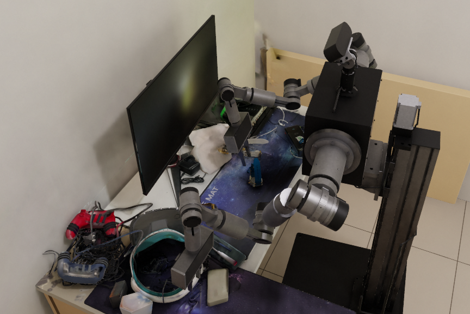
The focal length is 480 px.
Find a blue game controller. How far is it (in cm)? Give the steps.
Location: (76, 275)
Edge pixels: (57, 265), (104, 272)
Apparent size = √((104 − 57)² + (272 − 265)²) = 48 px
Actual size ≈ 14.7 cm
Distance from the camera = focal length × actual size ÷ apparent size = 480 × 14.7 ÷ 48 = 147.0 cm
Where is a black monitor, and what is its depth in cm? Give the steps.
Location: (192, 95)
Edge pixels: (142, 188), (195, 32)
Apparent size = √((195 − 142)² + (188 − 32)²) = 165 px
Actual size ≈ 58.1 cm
Distance from the camera = focal length × actual size ÷ apparent size = 480 × 58.1 ÷ 165 = 169.0 cm
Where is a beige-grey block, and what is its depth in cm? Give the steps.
Location: (216, 276)
Edge pixels: (217, 268), (217, 304)
Apparent size = 304 − 268 = 36 px
Actual size ≈ 11.5 cm
Distance from the camera = focal length × actual size ÷ apparent size = 480 × 11.5 ÷ 36 = 153.3 cm
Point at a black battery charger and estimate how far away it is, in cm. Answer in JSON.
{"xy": [192, 168], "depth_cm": 194.7}
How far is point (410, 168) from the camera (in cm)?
145.7
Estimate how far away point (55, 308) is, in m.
1.65
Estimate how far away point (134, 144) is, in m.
1.51
